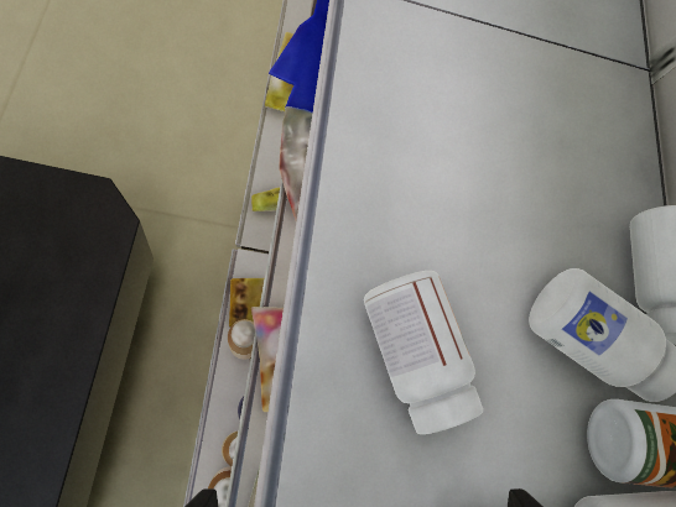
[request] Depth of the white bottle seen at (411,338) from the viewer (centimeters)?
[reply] About 28.0 cm.
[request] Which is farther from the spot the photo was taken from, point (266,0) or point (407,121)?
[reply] Point (266,0).
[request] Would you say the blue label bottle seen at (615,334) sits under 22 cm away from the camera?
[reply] No.
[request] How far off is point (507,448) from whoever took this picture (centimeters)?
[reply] About 31.8 cm.
